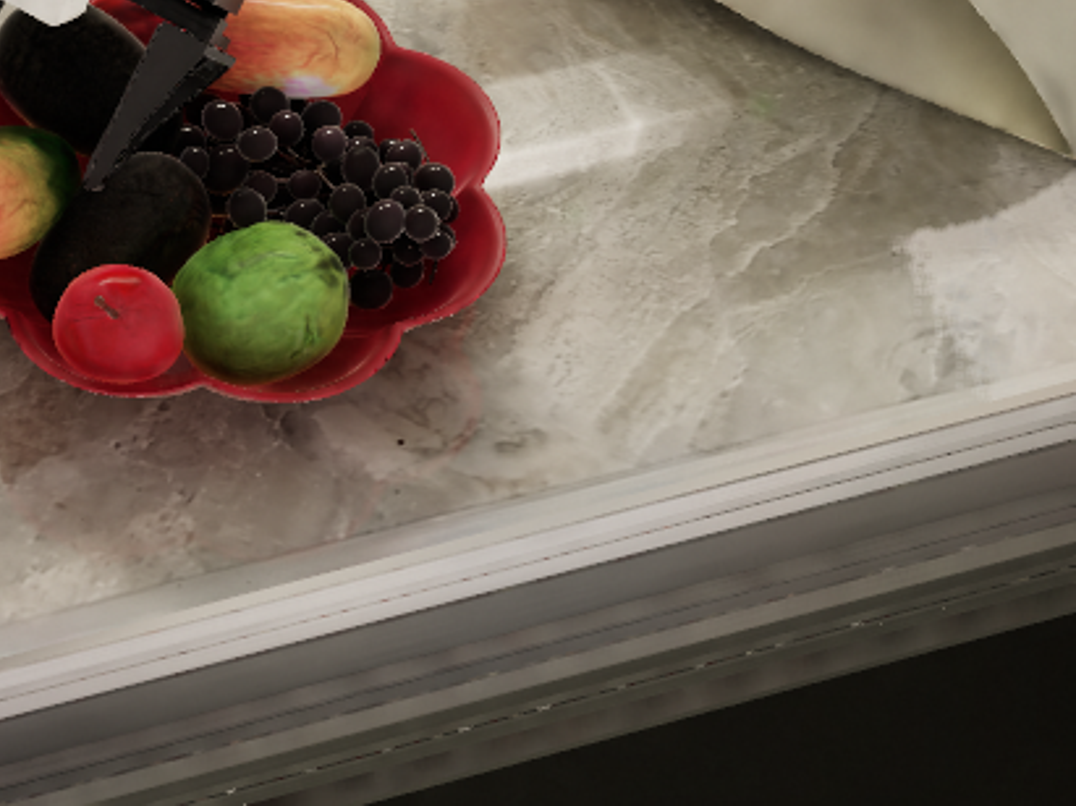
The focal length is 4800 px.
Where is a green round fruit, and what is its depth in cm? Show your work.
Position in the image: (247, 286)
Edge pixels: (237, 230), (286, 379)
Size in the image = √((286 - 237)² + (379 - 230)²) = 157 px
True size ≈ 6.3 cm
Distance from the camera = focal length × true size / size in the image = 4800 × 6.3 / 157 = 192.6 cm
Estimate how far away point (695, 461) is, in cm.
194.5
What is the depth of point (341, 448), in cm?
193.7
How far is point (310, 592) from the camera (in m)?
1.90
